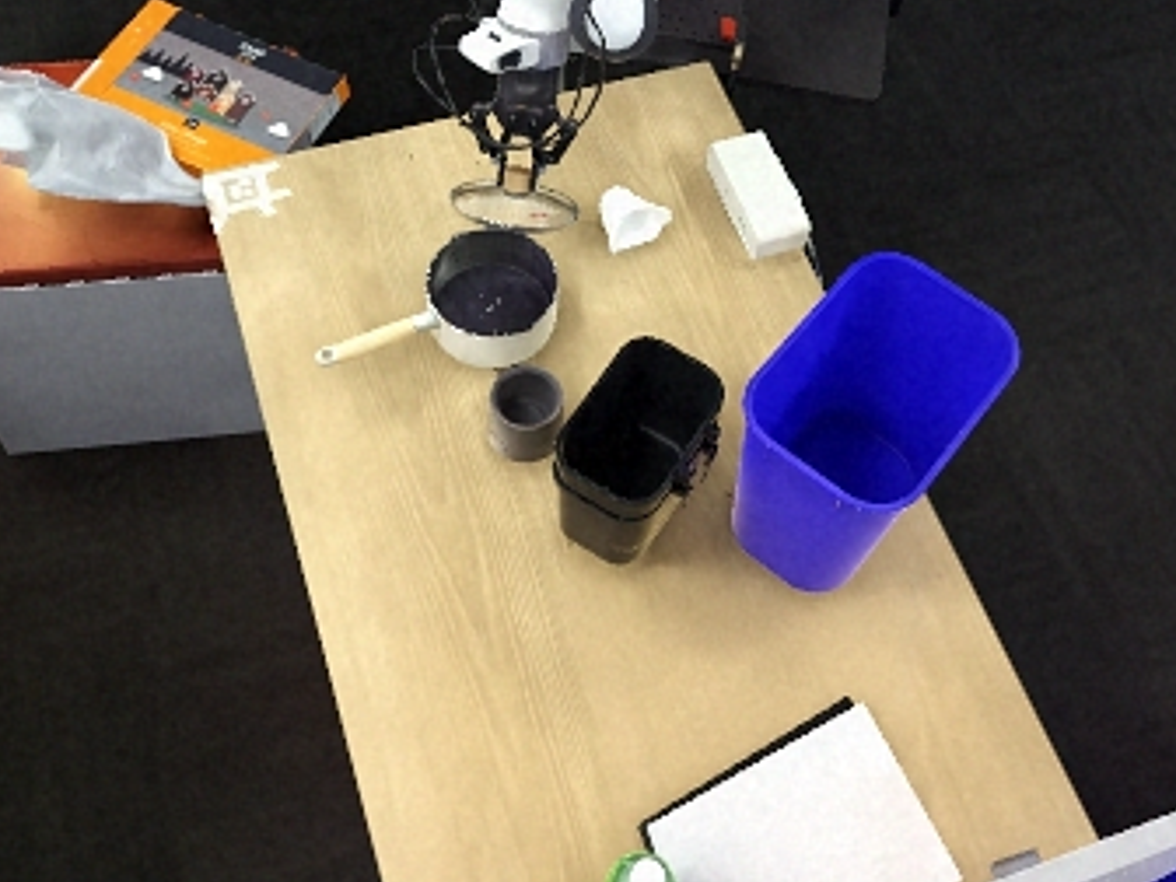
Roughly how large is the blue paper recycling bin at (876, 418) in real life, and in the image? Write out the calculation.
True span ≈ 38.9 cm
Edge pixels: (742, 549), (960, 287)
Span in pixels = sqrt((960 - 742)^2 + (549 - 287)^2) = 341 px
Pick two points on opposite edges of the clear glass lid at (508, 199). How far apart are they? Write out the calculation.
True span ≈ 16.4 cm
Edge pixels: (448, 199), (573, 199)
Span in pixels = 573 - 448 = 125 px
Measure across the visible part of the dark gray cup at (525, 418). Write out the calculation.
True span ≈ 11.5 cm
Edge pixels: (525, 364), (525, 462)
Span in pixels = 462 - 364 = 98 px
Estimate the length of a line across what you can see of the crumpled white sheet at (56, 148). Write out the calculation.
True span ≈ 14.7 cm
Edge pixels: (38, 192), (80, 94)
Span in pixels = sqrt((80 - 38)^2 + (192 - 94)^2) = 107 px
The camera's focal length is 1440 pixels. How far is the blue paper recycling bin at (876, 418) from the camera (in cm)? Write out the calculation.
Distance = focal length * true span / span in pixels = 1440 * 38.9 / 341 = 164.3 cm
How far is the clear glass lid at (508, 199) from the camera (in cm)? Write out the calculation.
Distance = focal length * true span / span in pixels = 1440 * 16.4 / 125 = 188.9 cm
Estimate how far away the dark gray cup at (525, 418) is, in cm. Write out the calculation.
Distance = focal length * true span / span in pixels = 1440 * 11.5 / 98 = 169.0 cm
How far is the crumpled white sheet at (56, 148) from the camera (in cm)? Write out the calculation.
Distance = focal length * true span / span in pixels = 1440 * 14.7 / 107 = 197.8 cm
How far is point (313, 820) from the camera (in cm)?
221.2
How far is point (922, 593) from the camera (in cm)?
167.6
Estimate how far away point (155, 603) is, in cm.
237.5
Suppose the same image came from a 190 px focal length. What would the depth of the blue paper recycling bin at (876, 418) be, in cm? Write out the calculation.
Distance = focal length * true span / span in pixels = 190 * 38.9 / 341 = 21.7 cm
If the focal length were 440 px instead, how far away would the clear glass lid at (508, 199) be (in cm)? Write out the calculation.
Distance = focal length * true span / span in pixels = 440 * 16.4 / 125 = 57.7 cm
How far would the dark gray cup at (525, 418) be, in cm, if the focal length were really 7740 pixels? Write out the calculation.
Distance = focal length * true span / span in pixels = 7740 * 11.5 / 98 = 908.3 cm
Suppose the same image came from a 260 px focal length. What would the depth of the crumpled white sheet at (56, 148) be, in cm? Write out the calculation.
Distance = focal length * true span / span in pixels = 260 * 14.7 / 107 = 35.7 cm
